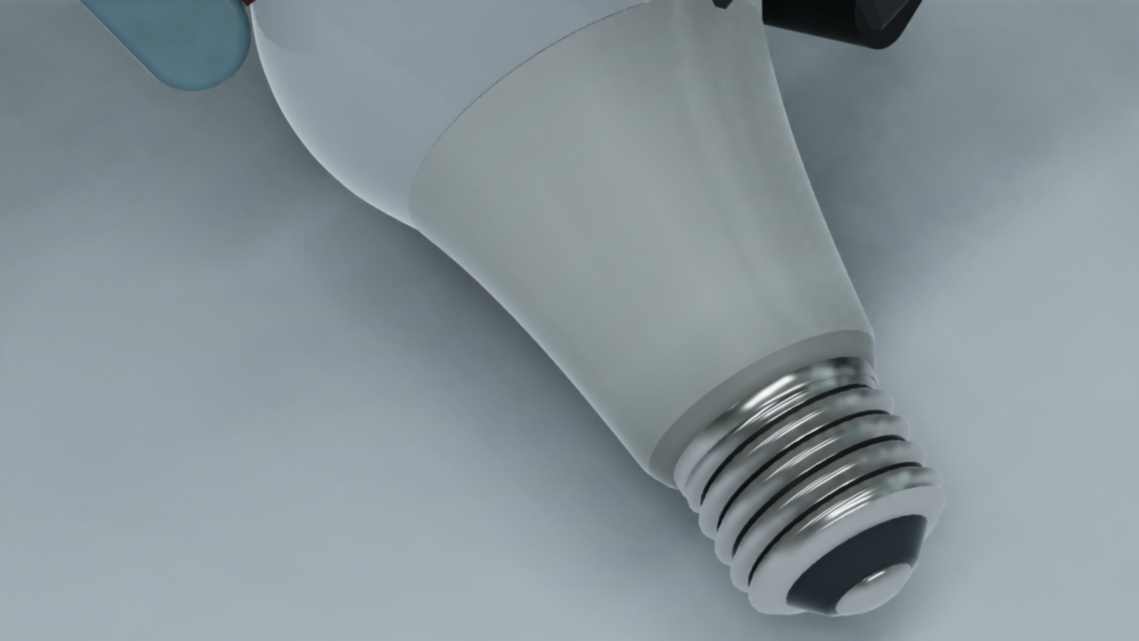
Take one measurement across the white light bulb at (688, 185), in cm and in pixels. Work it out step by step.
Physical span ≈ 4.0 cm
Edges: (533, 338), (781, 96)
Span in the image = √((781 − 533)² + (338 − 96)²) = 347 px
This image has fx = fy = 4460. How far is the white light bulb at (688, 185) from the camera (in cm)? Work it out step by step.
Distance = focal length × physical span ÷ span in the image = 4460 × 4.0 ÷ 347 = 51.4 cm
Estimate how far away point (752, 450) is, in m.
0.497
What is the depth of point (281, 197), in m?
0.575
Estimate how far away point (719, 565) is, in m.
0.539
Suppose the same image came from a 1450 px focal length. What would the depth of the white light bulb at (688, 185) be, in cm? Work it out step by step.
Distance = focal length × physical span ÷ span in the image = 1450 × 4.0 ÷ 347 = 16.7 cm
